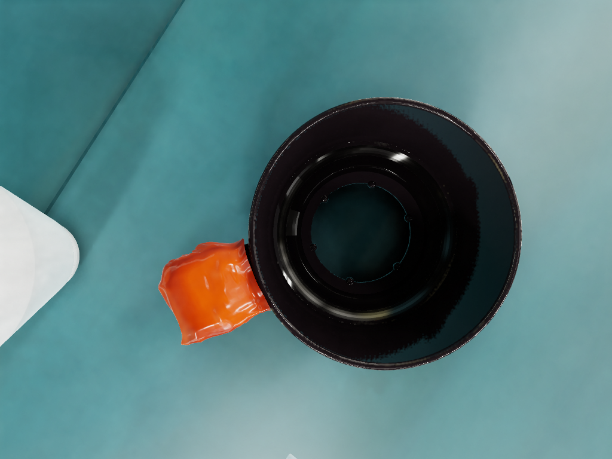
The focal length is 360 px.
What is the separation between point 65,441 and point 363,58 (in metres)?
0.219

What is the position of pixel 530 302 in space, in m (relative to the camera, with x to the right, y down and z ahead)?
(0.101, 0.033, 0.162)

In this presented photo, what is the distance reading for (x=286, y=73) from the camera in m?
0.163

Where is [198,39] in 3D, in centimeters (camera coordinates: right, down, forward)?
(-4.8, -8.6, 16.3)

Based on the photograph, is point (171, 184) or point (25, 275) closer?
point (25, 275)

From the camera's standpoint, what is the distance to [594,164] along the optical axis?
0.162 m

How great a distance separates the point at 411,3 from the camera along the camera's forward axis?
6.42 inches

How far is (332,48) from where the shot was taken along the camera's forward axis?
0.535 ft

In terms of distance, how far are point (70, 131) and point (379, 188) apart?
143 mm

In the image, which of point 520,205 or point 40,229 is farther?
point 520,205

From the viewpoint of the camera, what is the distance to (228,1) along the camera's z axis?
163mm

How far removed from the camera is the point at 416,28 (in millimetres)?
163

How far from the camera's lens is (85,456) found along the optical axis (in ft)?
0.535

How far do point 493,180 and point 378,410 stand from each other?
0.115 metres

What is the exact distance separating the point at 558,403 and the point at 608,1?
0.182 metres

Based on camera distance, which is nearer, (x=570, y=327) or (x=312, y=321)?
(x=312, y=321)

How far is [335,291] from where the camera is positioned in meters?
0.135
